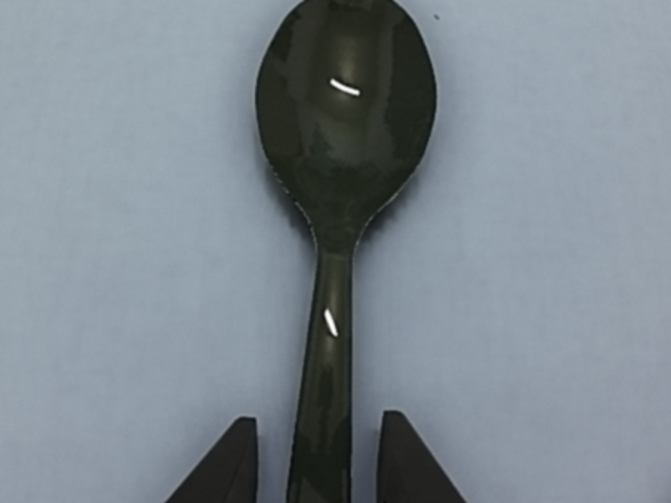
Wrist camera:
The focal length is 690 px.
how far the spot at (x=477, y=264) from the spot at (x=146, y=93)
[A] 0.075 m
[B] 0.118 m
A
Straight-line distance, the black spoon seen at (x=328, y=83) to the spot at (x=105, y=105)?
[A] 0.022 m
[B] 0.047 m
B
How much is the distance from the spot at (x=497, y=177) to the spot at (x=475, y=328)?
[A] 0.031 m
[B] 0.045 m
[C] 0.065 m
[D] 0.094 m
A
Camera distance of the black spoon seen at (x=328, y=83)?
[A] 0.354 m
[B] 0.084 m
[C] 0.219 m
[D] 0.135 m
D
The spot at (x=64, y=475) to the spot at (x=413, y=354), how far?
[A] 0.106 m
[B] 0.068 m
B
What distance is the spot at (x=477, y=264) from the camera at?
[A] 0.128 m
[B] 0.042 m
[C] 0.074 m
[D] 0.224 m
A
